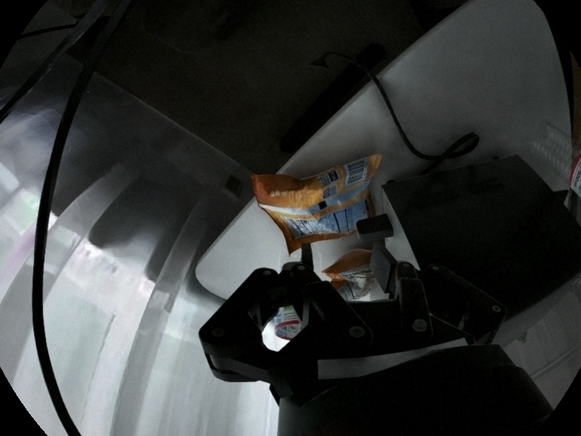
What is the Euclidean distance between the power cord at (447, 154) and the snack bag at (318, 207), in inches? 6.5
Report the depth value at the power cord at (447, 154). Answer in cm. 20.7
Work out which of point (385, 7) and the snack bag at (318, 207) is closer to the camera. snack bag at (318, 207)
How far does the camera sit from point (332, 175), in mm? 219
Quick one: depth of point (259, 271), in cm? 11.6
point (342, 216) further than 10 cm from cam Yep
